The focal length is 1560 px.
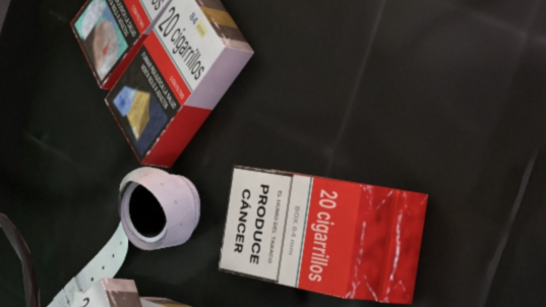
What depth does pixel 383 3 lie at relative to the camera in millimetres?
803

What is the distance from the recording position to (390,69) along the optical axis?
31.29 inches

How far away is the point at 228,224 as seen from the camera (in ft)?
2.630

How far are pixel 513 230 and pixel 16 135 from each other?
1.347ft

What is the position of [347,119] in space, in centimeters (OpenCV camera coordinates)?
(3.9, -1.8, 81.3)

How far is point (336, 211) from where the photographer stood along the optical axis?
2.455ft

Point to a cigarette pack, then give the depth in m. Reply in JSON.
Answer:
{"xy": [299, 210], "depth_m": 0.766}

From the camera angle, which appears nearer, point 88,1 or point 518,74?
point 518,74

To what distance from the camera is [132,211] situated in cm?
88.9

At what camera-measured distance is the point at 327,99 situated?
82.5cm

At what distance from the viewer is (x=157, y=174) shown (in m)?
0.872

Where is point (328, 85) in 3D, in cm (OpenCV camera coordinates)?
(3.0, -3.6, 82.5)

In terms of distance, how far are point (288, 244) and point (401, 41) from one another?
0.119 m

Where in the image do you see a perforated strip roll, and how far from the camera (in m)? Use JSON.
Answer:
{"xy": [177, 193], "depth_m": 0.868}

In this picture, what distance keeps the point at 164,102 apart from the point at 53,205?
0.143 metres

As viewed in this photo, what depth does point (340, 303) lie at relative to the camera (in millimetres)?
803

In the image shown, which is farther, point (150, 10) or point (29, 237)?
point (29, 237)

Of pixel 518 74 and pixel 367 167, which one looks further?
pixel 367 167

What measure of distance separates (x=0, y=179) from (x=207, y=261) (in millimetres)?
215
